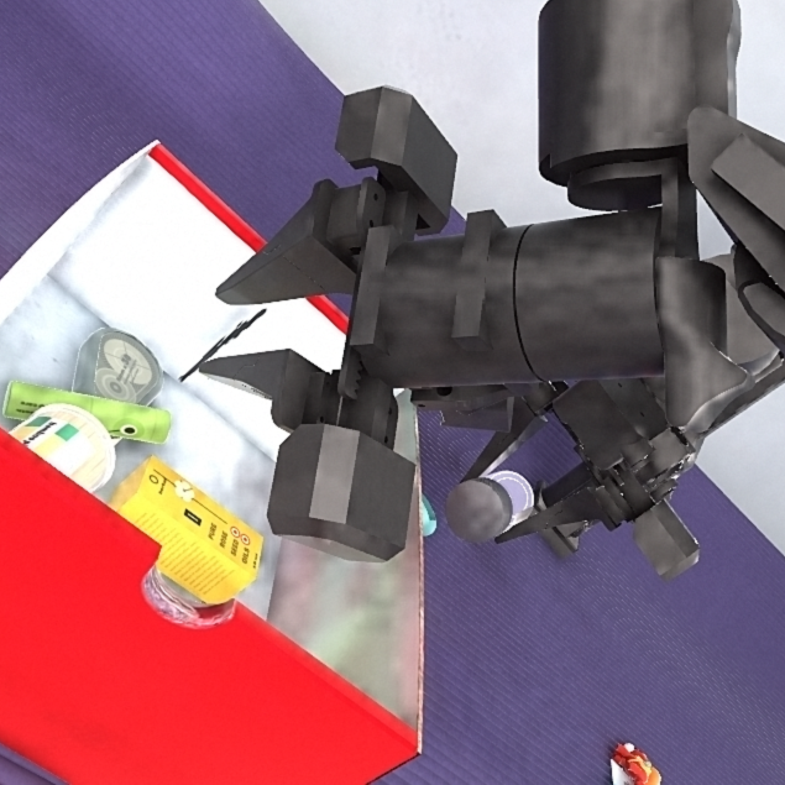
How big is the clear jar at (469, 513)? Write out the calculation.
Actual size ≈ 4.1 cm
Edge pixels: (448, 524), (509, 494)
Size in pixels = √((509 - 448)² + (524 - 494)²) = 68 px
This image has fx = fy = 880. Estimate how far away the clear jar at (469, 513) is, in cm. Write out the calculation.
Distance from the camera = focal length · actual size / size in pixels = 880 · 4.1 / 68 = 53.1 cm
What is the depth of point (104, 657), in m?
0.288
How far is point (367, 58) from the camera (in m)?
0.875
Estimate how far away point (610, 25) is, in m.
0.286
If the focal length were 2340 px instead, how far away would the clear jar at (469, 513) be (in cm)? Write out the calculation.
Distance from the camera = focal length · actual size / size in pixels = 2340 · 4.1 / 68 = 141.1 cm
